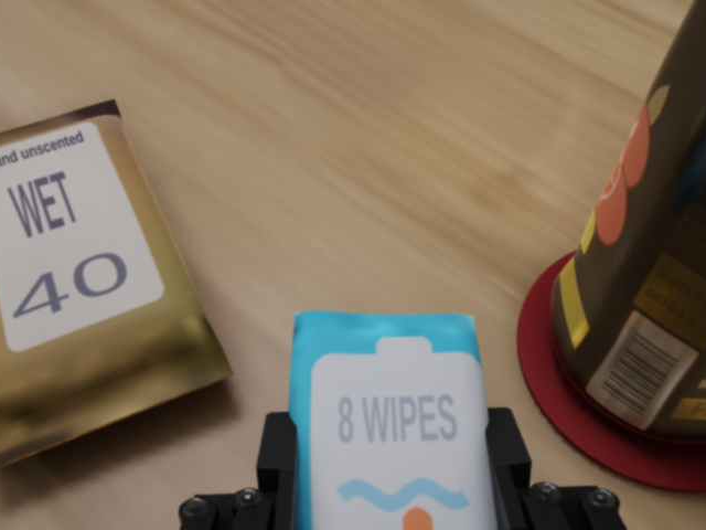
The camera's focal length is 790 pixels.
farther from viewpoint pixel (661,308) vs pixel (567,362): pixel (567,362)
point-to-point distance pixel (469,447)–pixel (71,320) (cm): 12
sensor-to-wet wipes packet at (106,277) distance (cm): 24
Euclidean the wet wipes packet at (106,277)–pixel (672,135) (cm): 16
